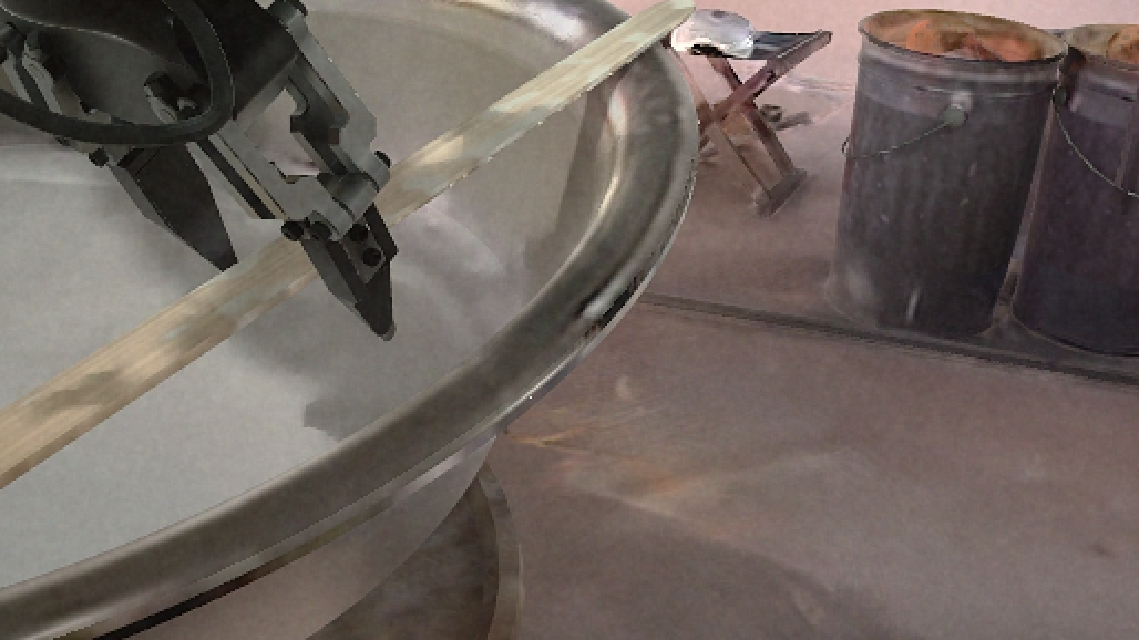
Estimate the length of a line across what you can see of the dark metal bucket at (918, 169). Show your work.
True span ≈ 27.3 cm
Opposite edges: (846, 157), (1029, 188)
Span in pixels = √((1029 - 846)² + (188 - 157)²) = 186 px
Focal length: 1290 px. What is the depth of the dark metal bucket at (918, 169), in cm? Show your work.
Depth = focal length × true span / span in pixels = 1290 × 27.3 / 186 = 189.3 cm
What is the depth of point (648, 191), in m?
0.419
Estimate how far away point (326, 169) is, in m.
0.343
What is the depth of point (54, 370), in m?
0.516
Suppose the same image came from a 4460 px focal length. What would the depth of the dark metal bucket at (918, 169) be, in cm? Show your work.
Depth = focal length × true span / span in pixels = 4460 × 27.3 / 186 = 654.6 cm
